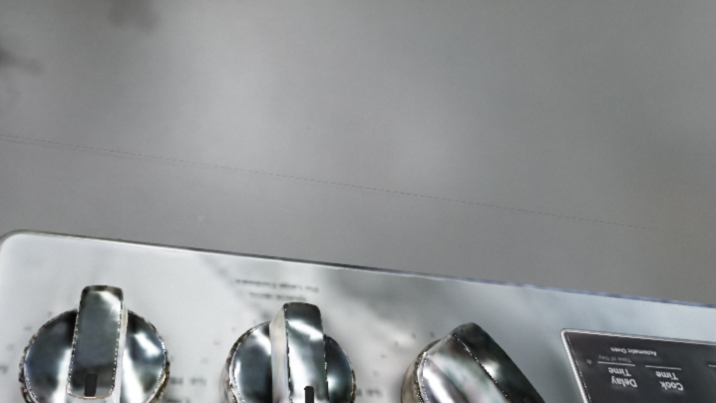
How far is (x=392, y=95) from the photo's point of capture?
151.8 centimetres

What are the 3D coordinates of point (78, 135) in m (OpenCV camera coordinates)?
(-0.537, -0.128, 1.233)

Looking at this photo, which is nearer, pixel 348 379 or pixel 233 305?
pixel 348 379

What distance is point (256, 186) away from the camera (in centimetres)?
130.9

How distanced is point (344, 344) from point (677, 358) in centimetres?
16.7

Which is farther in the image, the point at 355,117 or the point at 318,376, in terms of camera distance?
the point at 355,117

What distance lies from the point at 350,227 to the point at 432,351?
3.544 ft

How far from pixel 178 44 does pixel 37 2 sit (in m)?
0.294

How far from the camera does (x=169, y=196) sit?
4.067 ft

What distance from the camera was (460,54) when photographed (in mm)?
1639

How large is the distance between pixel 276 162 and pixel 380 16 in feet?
1.644

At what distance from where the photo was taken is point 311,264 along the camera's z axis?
0.296 metres

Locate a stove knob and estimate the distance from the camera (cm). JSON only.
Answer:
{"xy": [285, 389], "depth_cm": 21.3}

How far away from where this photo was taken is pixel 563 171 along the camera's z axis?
1.583m

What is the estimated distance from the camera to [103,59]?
51.96 inches

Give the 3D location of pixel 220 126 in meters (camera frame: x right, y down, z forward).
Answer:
(-0.282, -0.155, 1.341)

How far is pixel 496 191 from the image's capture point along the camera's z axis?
1.495 m

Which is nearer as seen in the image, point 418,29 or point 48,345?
point 48,345
